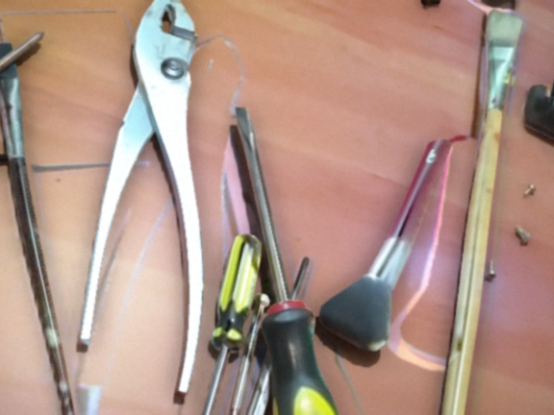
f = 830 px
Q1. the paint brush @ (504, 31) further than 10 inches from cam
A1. Yes

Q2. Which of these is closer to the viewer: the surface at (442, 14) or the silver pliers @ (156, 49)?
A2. The silver pliers @ (156, 49)

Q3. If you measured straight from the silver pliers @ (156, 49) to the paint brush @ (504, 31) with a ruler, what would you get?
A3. 8.7 inches

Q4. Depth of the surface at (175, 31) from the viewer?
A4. 16.4 inches

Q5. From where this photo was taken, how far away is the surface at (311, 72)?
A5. 17.4 inches

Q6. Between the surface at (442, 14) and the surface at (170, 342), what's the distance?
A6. 10.7 inches

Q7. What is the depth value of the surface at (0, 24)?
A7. 15.5 inches

